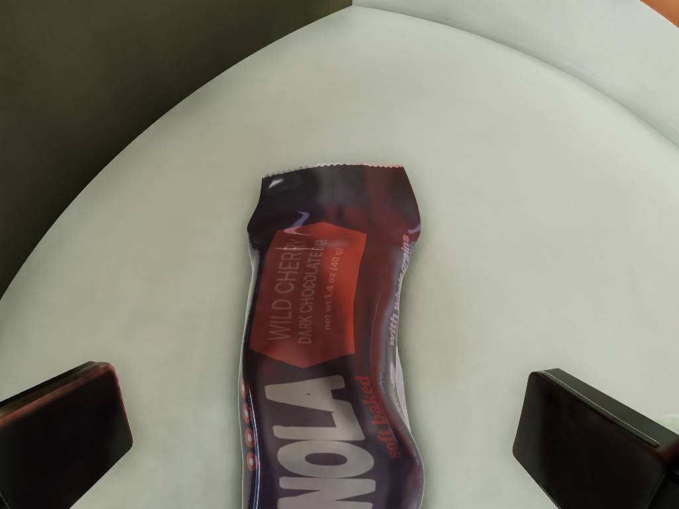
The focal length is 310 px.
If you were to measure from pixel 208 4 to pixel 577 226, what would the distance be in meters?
0.228

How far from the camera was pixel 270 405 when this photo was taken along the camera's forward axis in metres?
0.064

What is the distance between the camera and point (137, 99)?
130 mm

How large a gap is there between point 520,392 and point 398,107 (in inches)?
5.53

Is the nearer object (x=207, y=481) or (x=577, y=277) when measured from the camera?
(x=207, y=481)

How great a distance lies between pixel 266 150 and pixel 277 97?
46 mm

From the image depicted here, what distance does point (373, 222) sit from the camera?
9.3 cm

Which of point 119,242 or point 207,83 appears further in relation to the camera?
point 207,83

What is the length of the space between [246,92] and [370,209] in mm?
120

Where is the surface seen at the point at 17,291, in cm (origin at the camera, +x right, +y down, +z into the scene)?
(-15.4, 1.8, 9.3)

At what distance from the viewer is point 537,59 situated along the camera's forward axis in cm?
21.3

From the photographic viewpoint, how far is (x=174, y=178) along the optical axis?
4.87 inches

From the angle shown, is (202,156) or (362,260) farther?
(202,156)

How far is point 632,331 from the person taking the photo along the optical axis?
87mm

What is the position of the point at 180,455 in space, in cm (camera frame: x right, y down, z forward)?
(-4.6, 5.8, 7.0)

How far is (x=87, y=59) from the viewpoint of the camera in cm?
9.1

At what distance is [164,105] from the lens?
0.148 metres
